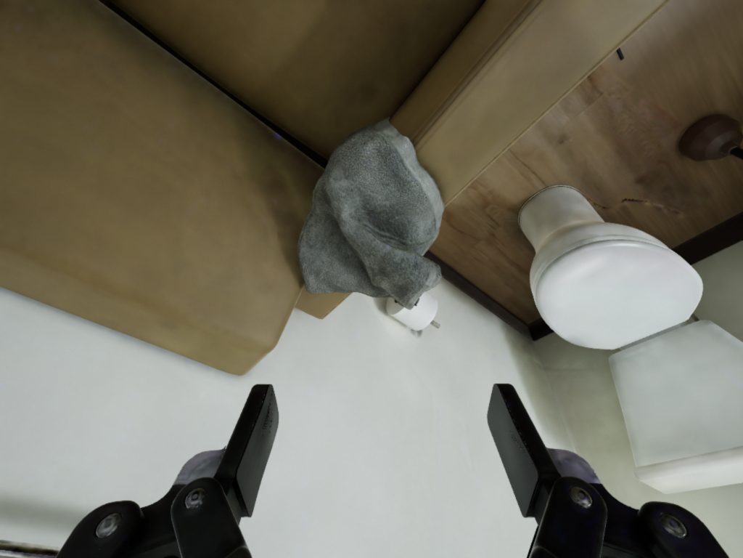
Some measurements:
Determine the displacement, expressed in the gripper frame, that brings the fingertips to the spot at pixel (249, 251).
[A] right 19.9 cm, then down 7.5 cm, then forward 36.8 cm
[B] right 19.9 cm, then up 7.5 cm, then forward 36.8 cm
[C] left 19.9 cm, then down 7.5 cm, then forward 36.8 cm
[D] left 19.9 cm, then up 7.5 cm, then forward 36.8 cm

C

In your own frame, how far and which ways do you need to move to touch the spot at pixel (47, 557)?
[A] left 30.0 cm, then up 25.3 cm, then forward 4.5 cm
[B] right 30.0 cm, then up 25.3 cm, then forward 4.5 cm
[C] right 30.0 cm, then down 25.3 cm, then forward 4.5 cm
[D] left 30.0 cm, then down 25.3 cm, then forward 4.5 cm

D

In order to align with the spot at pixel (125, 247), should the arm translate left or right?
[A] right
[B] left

B

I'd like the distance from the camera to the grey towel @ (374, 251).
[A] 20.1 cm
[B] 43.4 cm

B

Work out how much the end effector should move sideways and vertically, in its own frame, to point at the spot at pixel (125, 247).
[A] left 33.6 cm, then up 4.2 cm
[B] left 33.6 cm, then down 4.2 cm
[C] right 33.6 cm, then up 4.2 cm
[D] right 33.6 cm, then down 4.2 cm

B

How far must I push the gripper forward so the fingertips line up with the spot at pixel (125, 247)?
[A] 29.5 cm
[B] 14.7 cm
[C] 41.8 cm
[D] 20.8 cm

A

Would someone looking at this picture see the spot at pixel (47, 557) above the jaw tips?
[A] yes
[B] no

B

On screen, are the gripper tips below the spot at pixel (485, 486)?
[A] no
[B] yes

A

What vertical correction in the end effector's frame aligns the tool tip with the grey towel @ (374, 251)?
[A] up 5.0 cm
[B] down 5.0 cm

B

